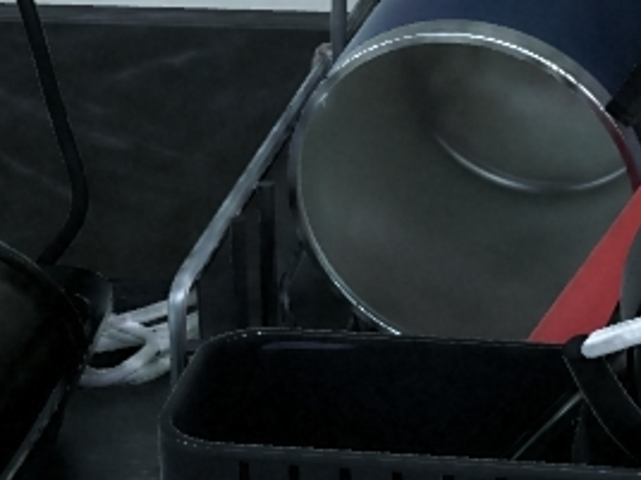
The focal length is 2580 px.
Q1. What's the depth to point [10, 189] in inches? Leave out the unit.
A1. 39.5

Q2. How far does point [190, 235] lie from the point of view of this shot in inches? Leave out the unit.
A2. 39.2

Q3. Estimate the distance from the camera to point [333, 22]. (in inches) Leave out the unit.
A3. 27.4

Q4. Depth to point [359, 225], please. (in inches) Leave out the unit.
A4. 25.9

Q5. What depth would a depth sensor at the camera report for point [477, 278] in inches? Leave out the unit.
A5. 26.2

